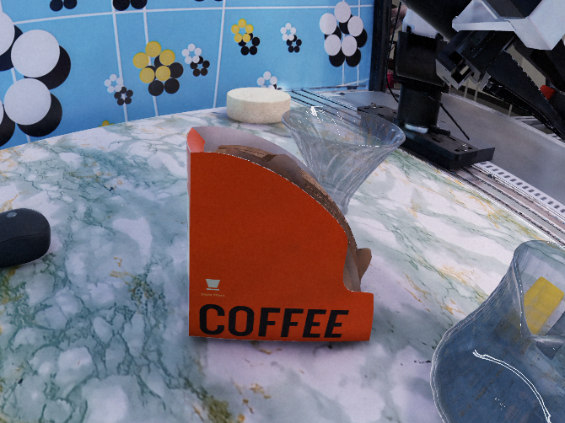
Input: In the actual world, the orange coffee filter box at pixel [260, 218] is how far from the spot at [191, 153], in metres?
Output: 0.047 m
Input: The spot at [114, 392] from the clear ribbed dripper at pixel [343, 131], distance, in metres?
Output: 0.310 m
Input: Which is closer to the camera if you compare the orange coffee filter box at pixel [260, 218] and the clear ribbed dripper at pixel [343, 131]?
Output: The orange coffee filter box
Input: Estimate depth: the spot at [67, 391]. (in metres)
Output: 0.189 m
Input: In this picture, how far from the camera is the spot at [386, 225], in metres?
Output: 0.386 m
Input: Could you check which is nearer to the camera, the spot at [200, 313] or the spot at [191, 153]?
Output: The spot at [191, 153]
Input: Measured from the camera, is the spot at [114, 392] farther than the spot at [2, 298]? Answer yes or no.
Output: No
